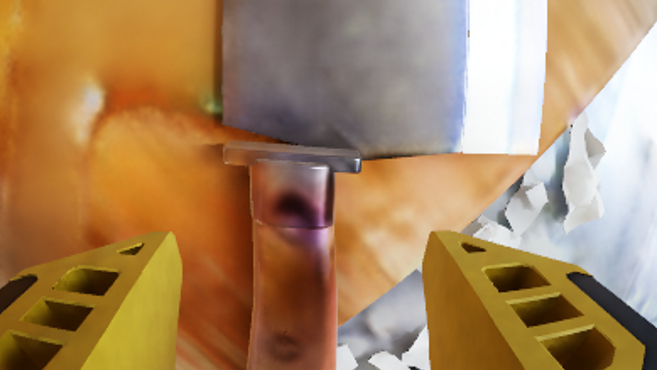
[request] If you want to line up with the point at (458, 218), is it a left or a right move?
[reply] right
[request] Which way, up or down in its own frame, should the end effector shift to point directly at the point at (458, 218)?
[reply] down
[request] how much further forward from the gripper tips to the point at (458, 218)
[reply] about 2.1 centimetres
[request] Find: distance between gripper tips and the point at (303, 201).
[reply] about 1.1 centimetres
